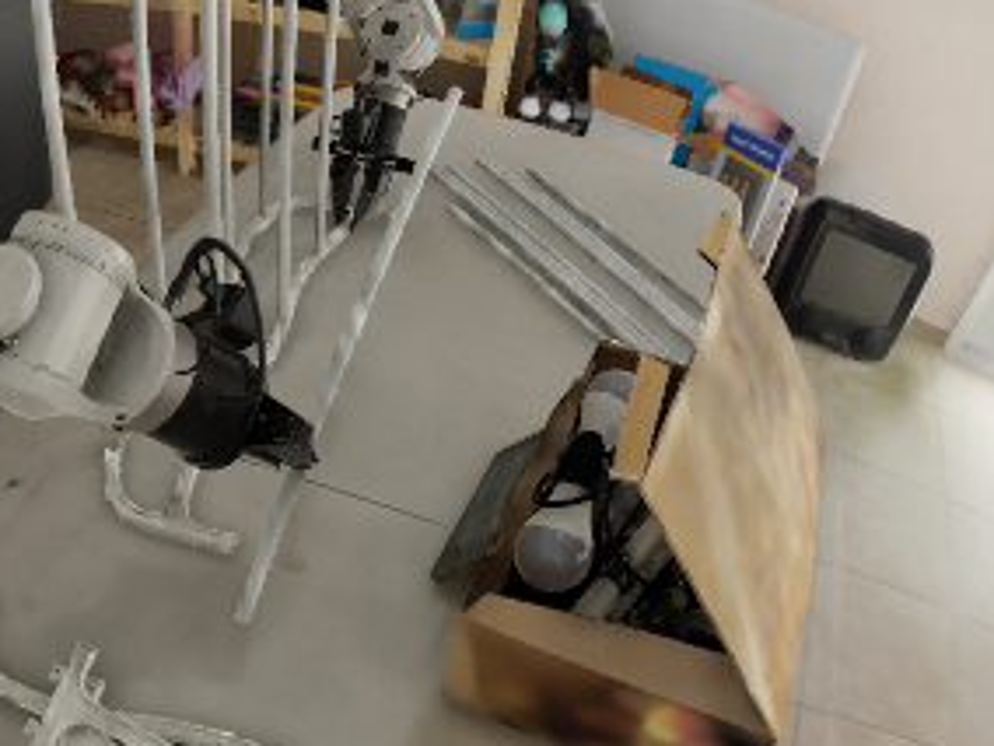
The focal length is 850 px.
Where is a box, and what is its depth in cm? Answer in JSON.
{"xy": [561, 684], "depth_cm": 57.3}
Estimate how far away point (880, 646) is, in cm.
162.8
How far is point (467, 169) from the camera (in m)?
1.207
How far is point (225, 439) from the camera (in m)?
0.530
